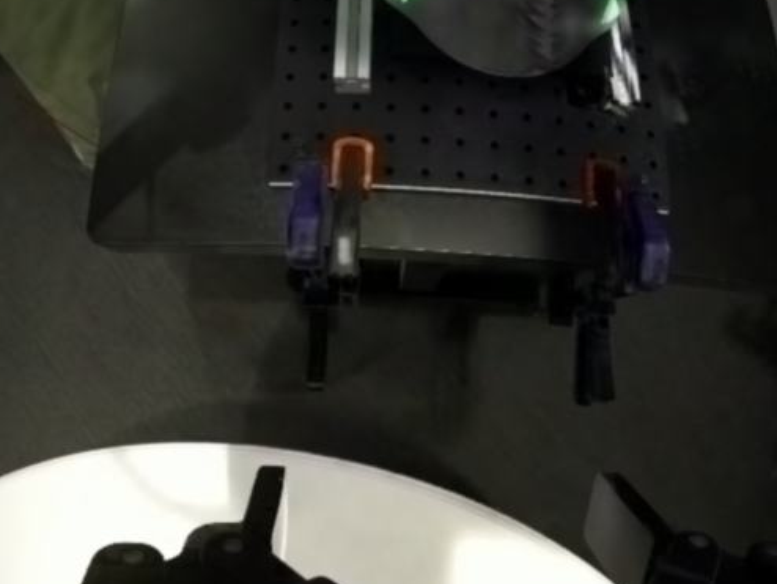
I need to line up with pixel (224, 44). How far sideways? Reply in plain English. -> That's 12.0cm left.
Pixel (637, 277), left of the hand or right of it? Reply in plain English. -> Right, as far as I can tell.
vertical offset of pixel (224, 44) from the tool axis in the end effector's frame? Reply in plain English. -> Shift 20.7cm up to line up.
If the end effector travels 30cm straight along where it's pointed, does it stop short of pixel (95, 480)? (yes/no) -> no
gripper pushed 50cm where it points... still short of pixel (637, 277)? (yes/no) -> no
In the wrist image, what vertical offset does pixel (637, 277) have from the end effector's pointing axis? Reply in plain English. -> Roughly 3.4cm up.
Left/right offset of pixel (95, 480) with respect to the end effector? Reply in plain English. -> Should be 19.9cm left.
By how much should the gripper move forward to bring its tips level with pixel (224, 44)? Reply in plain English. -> About 34.5cm along the axis.
